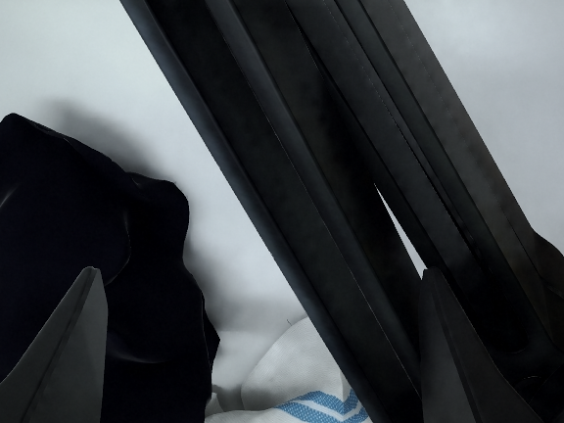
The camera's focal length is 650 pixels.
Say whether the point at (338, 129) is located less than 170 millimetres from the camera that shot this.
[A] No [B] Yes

B

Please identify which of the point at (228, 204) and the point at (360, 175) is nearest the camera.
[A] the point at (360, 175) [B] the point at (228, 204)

A

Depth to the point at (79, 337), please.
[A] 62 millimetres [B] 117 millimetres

B

